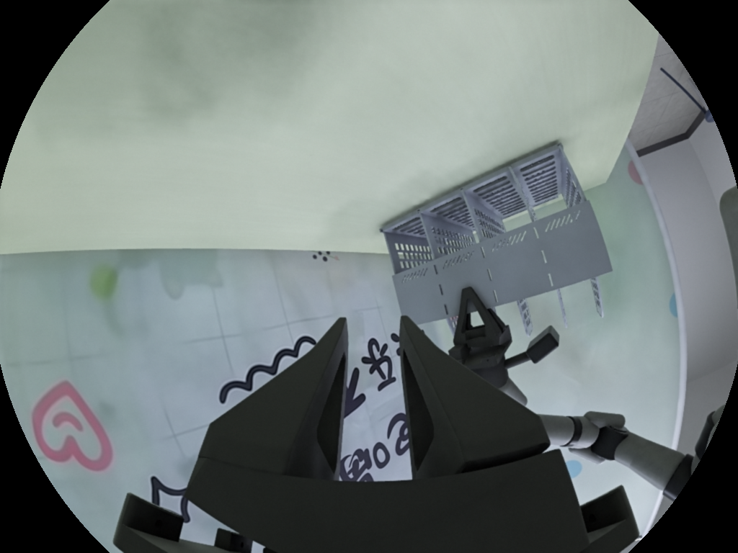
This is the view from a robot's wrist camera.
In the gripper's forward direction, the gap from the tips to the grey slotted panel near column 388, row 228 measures 33.2 cm.
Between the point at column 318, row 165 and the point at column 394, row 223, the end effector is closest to the point at column 318, row 165.
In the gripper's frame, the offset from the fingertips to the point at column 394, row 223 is 4.0 cm to the right, 6.8 cm down and 32.6 cm forward.
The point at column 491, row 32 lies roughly 20.0 cm from the fingertips.
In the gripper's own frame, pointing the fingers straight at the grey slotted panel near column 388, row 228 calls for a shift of 3.1 cm to the right and 7.9 cm down.
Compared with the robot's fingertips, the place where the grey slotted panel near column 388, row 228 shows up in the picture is higher.
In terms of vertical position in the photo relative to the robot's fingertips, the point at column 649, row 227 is further up.
